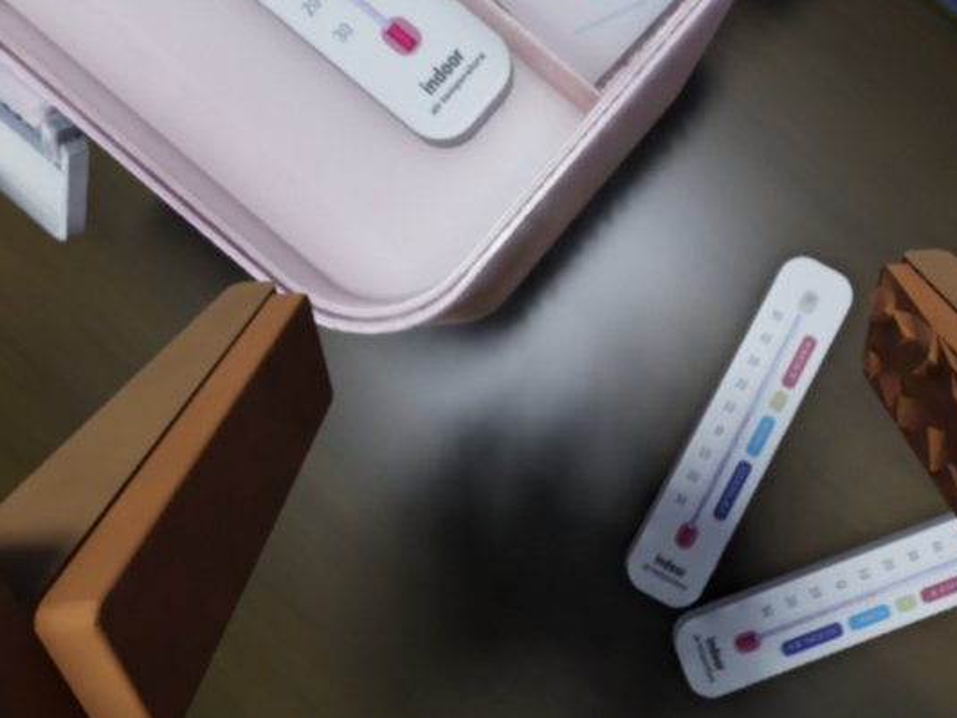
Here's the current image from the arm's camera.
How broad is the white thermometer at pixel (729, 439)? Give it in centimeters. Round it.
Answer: Roughly 3cm.
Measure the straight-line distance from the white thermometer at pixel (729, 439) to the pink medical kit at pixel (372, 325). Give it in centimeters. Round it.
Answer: Roughly 17cm.
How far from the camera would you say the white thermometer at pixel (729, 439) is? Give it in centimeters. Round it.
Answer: Roughly 27cm.
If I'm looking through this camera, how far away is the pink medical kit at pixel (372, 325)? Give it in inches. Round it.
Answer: Roughly 6in.
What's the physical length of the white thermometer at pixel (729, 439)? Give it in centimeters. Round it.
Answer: Roughly 14cm.
